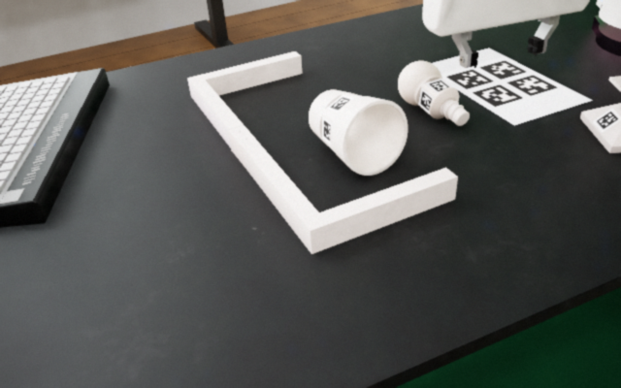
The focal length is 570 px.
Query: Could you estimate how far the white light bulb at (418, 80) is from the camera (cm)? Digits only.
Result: 72.7
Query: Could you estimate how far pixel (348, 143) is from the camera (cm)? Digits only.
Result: 69.0
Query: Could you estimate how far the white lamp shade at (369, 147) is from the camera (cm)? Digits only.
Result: 67.4
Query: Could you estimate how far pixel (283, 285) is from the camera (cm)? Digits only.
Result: 51.3
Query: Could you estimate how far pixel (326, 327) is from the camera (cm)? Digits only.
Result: 47.2
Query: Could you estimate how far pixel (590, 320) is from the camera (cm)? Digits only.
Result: 135.5
